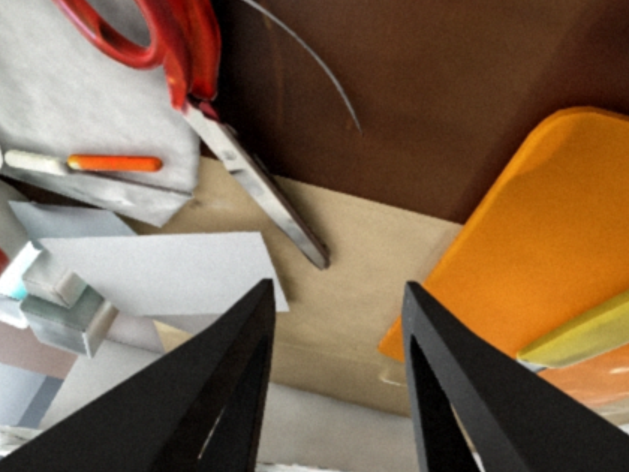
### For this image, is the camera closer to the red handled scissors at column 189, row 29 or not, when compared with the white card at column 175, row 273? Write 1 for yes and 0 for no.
1

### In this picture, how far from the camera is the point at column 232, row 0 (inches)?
5.0 in

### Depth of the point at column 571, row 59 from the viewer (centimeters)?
12.1 cm

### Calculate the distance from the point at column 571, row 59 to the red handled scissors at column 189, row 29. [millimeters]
115 mm

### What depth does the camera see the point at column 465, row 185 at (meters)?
0.166 m

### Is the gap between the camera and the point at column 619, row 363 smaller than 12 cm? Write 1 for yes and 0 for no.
0

